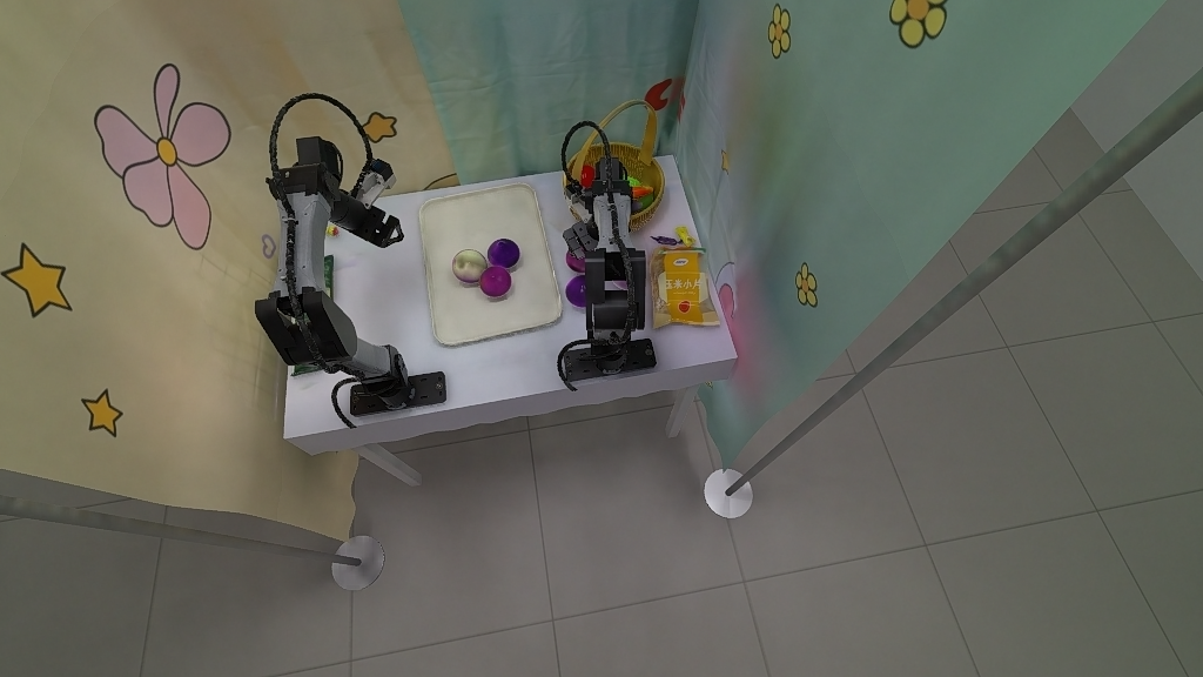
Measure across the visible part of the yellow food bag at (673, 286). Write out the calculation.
Physical span ≈ 12.9 cm
Endpoints: (652, 288), (708, 284)
Span in the image = √((708 − 652)² + (288 − 284)²) = 56 px
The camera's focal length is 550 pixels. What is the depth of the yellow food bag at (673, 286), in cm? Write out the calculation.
Distance = focal length × physical span / span in the image = 550 × 12.9 / 56 = 126.7 cm
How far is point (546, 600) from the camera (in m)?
1.69
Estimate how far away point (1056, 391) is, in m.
1.98
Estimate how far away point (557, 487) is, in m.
1.83
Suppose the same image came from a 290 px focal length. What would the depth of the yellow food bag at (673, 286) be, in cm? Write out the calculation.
Distance = focal length × physical span / span in the image = 290 × 12.9 / 56 = 66.8 cm
